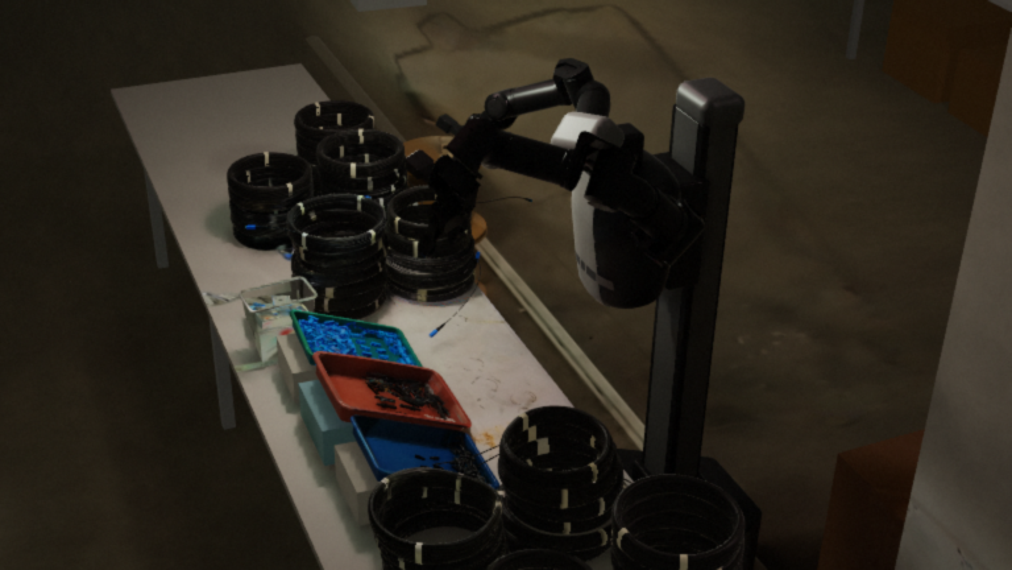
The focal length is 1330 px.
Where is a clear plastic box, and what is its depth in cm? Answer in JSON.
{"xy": [265, 316], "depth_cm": 337.8}
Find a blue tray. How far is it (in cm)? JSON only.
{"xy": [384, 458], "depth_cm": 296.0}
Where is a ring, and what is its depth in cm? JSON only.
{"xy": [417, 194], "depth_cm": 379.0}
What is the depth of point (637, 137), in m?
2.972
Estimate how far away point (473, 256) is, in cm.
377.5
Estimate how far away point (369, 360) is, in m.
3.276
